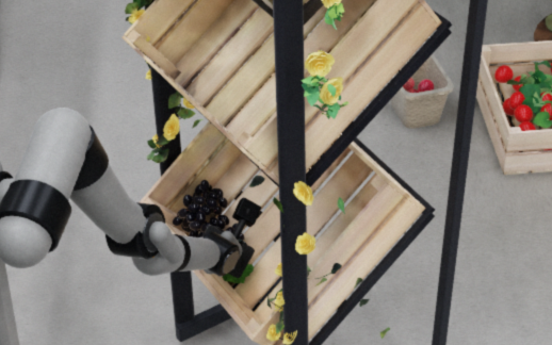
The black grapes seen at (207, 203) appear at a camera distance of 9.0 feet.
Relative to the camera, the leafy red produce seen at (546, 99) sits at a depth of 11.9 feet.
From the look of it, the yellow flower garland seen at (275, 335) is 8.1 feet from the camera.
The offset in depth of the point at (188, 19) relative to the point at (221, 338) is -1.9 feet.
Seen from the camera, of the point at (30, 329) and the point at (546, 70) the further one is the point at (546, 70).
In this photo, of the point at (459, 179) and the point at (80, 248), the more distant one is the point at (80, 248).
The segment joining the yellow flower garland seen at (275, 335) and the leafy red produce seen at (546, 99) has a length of 4.7 feet.
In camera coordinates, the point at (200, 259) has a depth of 7.6 feet.
